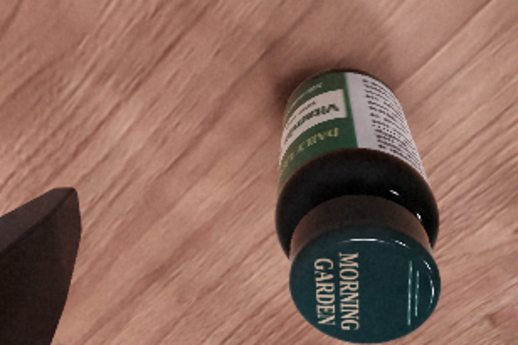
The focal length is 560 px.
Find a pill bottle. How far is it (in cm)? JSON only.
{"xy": [343, 249], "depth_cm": 14.1}
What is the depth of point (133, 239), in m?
0.285
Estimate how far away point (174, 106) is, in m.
0.252
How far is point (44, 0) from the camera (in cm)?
24.0
